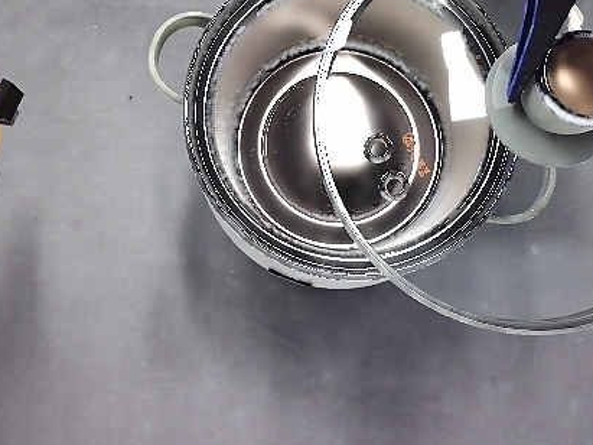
Compute the depth of the spot at 257,208 in camera coordinates. [centimetres] Just the number.
39.6
Give me the depth of the spot at 541,155. [centimetres] Just the number.
23.0
how far the spot at 541,155 from the spot at 126,57
[centimetres] Just the number.
39.3
Depth reading at the spot at 185,298? [centimetres] Just the number.
43.0
How far into the scene is the spot at 256,395, counting from the camera? [centimetres] Just the number.
42.0
